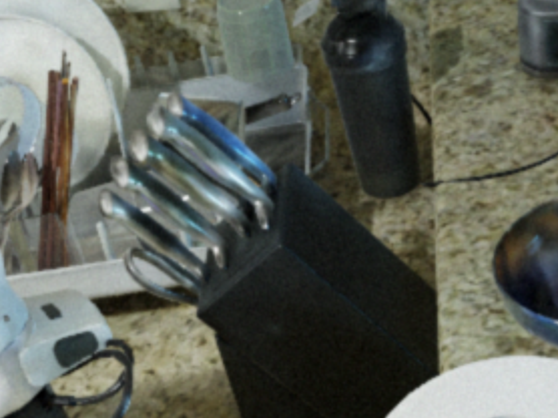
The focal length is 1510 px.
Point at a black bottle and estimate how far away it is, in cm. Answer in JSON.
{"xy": [390, 155], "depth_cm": 163.2}
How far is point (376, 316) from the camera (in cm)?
130.9
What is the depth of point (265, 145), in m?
1.76
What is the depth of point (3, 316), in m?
1.01
